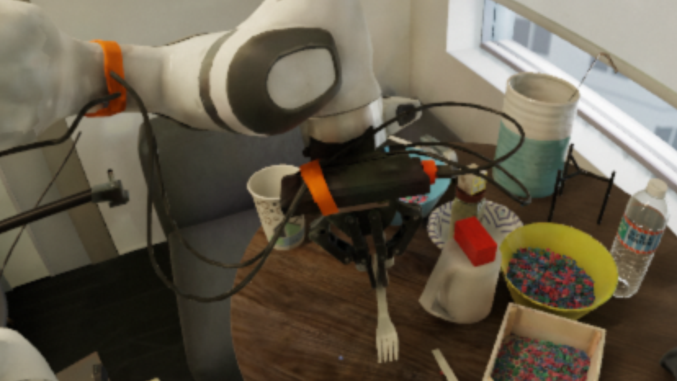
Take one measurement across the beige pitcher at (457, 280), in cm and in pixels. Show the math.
Real size: about 9.1 cm
Edge pixels: (430, 274), (495, 289)
Apparent size = sqrt((495 - 430)^2 + (289 - 274)^2) = 67 px
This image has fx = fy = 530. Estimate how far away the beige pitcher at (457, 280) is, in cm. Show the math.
Depth = focal length * real size / apparent size = 530 * 9.1 / 67 = 72.0 cm
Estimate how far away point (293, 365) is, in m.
0.67
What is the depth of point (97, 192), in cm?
77.8
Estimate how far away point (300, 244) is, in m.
0.83
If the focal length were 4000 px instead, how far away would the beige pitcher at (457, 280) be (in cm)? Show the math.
Depth = focal length * real size / apparent size = 4000 * 9.1 / 67 = 543.3 cm
